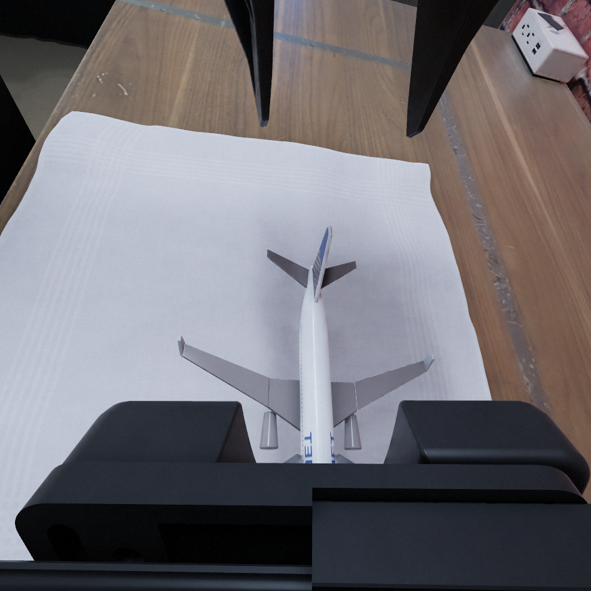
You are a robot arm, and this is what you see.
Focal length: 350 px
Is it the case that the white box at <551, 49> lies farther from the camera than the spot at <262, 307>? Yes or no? yes
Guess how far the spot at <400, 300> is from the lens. approximately 324 millimetres
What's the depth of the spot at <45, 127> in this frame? approximately 352 millimetres
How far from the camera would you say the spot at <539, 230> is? approximately 412 millimetres
